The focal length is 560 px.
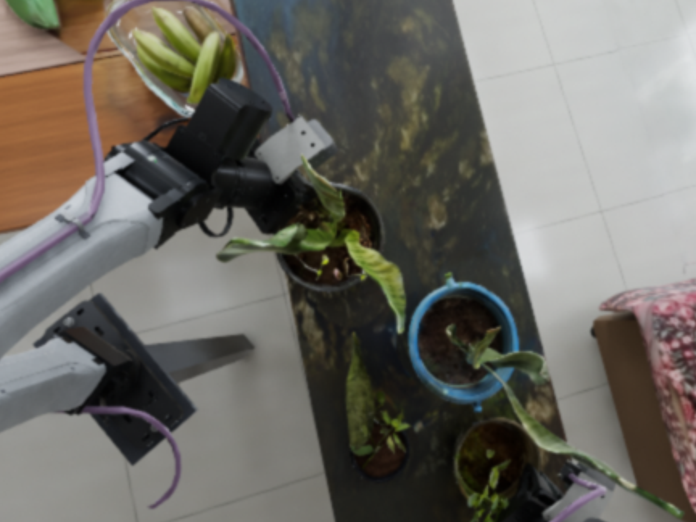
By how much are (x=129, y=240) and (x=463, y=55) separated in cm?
61.2

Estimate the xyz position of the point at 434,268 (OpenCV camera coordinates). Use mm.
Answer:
(128, 11, 816)

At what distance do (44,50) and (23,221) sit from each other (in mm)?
326

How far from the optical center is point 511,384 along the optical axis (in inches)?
31.47

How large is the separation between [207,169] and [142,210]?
0.089 meters

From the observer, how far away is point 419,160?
83.3 centimetres

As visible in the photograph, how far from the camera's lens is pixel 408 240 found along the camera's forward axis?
82.0 cm

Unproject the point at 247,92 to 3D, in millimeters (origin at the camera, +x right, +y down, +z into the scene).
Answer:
(-98, -166, 553)

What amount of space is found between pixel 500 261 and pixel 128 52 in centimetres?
75.7

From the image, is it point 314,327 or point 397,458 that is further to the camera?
point 314,327

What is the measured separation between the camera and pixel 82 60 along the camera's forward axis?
108.7 cm

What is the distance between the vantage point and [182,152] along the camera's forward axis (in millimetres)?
532

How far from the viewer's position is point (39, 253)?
0.406 metres

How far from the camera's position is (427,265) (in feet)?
2.678

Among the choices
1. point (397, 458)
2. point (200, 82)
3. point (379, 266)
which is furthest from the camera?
point (200, 82)

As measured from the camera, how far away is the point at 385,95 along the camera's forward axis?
843 millimetres
